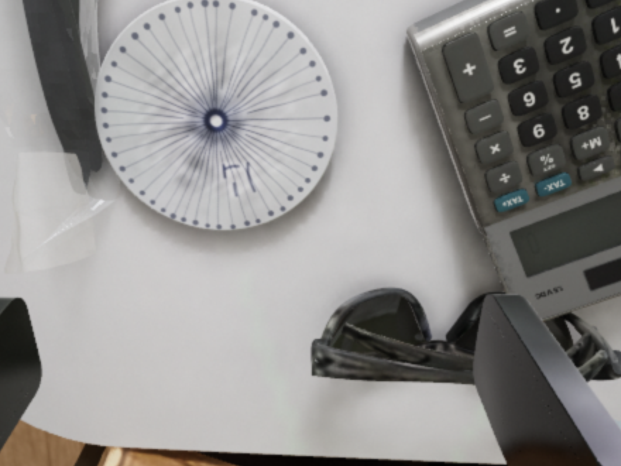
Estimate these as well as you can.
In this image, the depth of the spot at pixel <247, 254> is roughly 25 cm.
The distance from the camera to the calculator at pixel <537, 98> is 20 cm.
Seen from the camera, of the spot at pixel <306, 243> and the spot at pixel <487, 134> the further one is the spot at pixel <306, 243>.
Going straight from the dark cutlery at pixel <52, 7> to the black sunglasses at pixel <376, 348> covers 18 cm.
